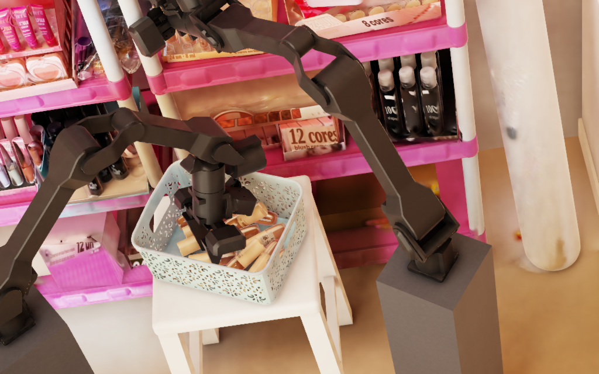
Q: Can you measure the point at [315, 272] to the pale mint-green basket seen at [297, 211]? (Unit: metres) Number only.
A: 0.12
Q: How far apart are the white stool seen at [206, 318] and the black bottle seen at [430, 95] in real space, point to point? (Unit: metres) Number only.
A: 0.60
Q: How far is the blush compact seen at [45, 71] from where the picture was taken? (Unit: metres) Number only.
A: 2.37
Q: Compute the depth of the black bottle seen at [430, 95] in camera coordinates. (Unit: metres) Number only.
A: 2.47
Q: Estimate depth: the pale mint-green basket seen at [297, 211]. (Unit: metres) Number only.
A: 2.31
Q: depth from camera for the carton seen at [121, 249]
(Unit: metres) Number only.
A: 2.85
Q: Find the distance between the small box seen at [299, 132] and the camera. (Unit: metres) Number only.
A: 2.54
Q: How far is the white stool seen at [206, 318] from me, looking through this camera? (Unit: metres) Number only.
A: 2.31
